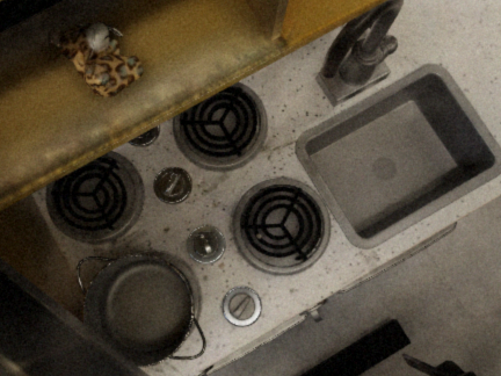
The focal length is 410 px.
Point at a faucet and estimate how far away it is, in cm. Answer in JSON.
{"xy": [353, 27], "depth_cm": 40.3}
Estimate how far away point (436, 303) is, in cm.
110.4
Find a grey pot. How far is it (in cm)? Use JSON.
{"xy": [122, 304], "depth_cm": 53.1}
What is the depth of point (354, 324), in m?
1.098
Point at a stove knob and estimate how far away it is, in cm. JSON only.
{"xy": [246, 304], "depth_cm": 52.9}
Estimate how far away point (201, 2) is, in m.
0.345
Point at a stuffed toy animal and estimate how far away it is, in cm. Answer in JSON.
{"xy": [111, 71], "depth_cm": 30.8}
